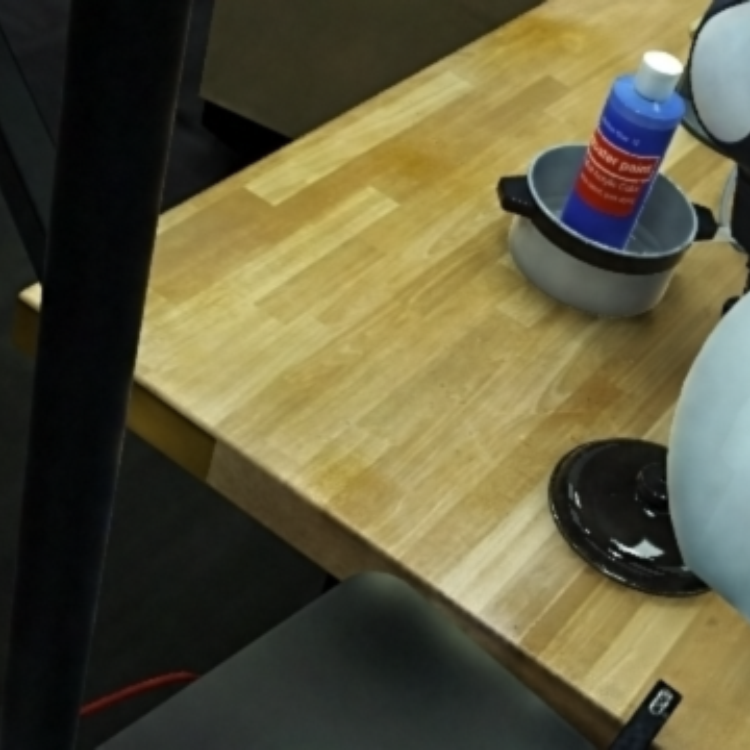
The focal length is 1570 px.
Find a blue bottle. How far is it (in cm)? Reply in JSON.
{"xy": [592, 203], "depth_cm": 106.9}
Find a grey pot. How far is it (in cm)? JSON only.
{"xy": [594, 284], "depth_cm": 105.9}
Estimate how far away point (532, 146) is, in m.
1.216
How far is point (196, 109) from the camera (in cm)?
244.7
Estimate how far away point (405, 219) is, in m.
1.098
